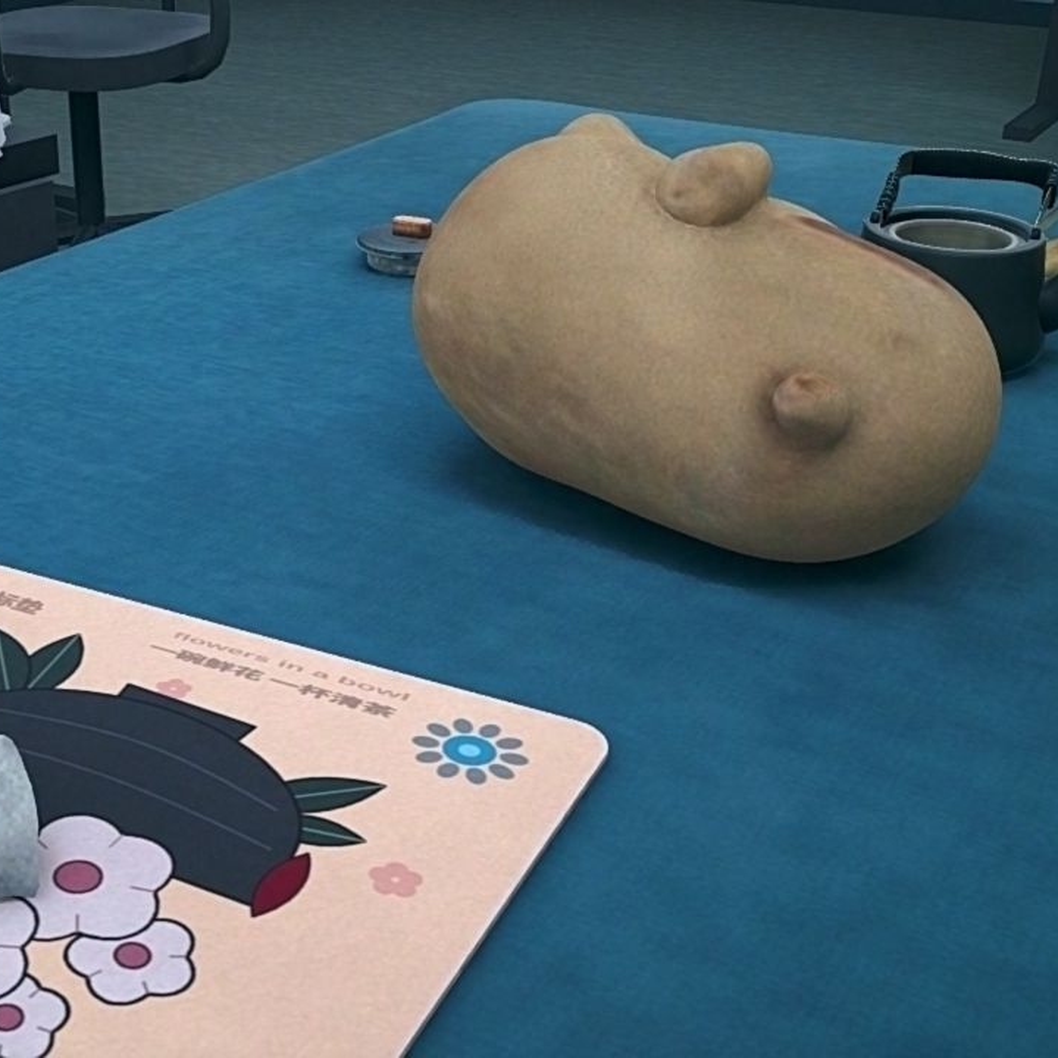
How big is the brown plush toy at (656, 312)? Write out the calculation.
Real span ≈ 21.0 cm
Edges: (437, 222), (990, 451)
Apparent span = √((990 − 437)² + (451 − 222)²) = 599 px
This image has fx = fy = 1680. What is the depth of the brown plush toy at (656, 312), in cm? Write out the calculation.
Depth = focal length × real span ÷ apparent span = 1680 × 21.0 ÷ 599 = 58.9 cm
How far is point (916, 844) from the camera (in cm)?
45.8
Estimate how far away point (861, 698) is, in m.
0.525
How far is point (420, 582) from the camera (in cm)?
59.5
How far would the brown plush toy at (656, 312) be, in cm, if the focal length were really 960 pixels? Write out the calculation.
Depth = focal length × real span ÷ apparent span = 960 × 21.0 ÷ 599 = 33.7 cm
